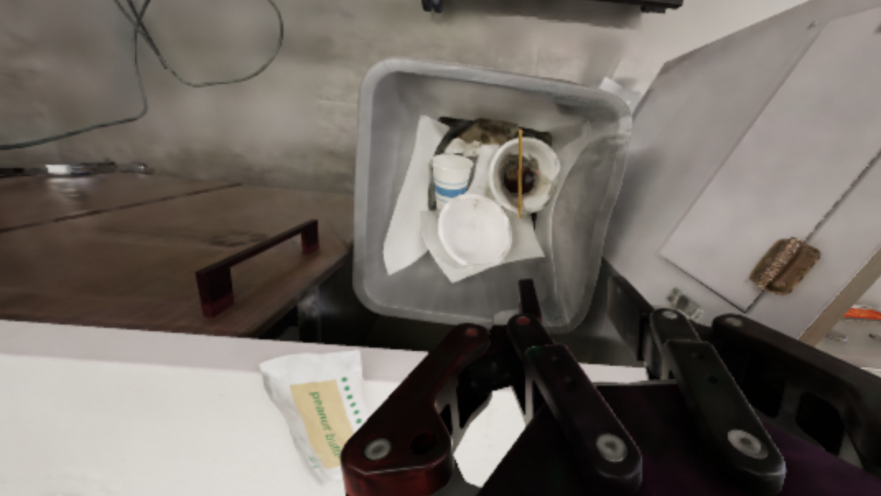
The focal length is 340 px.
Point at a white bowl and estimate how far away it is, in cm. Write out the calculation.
Location: (460, 231)
Endpoints: (438, 231), (512, 231)
Apparent size = 512 - 438 = 74 px
True size ~ 15.4 cm
Depth = focal length * true size / apparent size = 340 * 15.4 / 74 = 70.8 cm
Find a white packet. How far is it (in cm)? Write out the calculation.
Location: (331, 381)
Endpoints: (288, 425), (370, 409)
Apparent size = sqrt((370 - 288)**2 + (425 - 409)**2) = 84 px
True size ~ 6.0 cm
Depth = focal length * true size / apparent size = 340 * 6.0 / 84 = 24.3 cm
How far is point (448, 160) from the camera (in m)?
0.761
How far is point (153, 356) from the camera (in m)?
0.242
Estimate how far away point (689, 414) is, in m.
0.082
